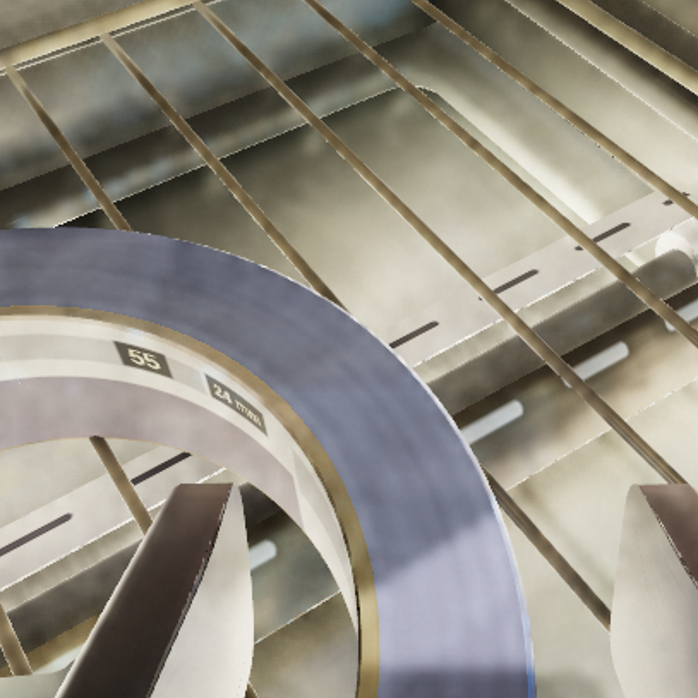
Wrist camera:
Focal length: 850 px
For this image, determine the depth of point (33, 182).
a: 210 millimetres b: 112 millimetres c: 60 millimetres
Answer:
a
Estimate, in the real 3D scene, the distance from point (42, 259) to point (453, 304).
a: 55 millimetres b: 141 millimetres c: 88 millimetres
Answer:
c
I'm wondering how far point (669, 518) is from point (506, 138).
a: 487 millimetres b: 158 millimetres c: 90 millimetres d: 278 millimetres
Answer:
b
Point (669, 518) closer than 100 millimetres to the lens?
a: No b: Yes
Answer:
b
